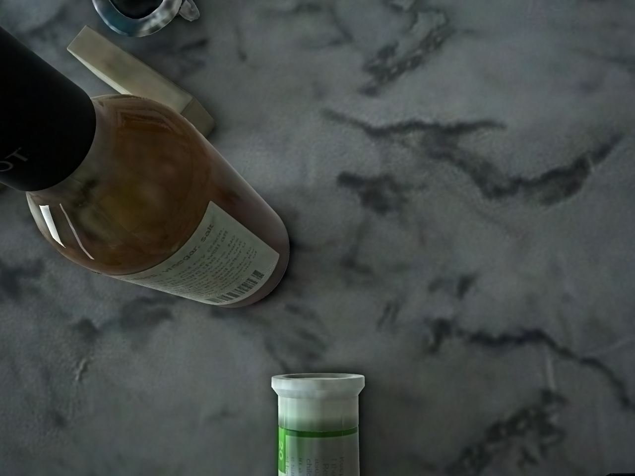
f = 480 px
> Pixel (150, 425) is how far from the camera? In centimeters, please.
20.3
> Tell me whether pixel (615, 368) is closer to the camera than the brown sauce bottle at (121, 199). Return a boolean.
False
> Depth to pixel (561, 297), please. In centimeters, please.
18.4
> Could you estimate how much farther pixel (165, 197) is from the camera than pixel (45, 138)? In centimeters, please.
2.6
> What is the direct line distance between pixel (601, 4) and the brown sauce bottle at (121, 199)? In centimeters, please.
21.5
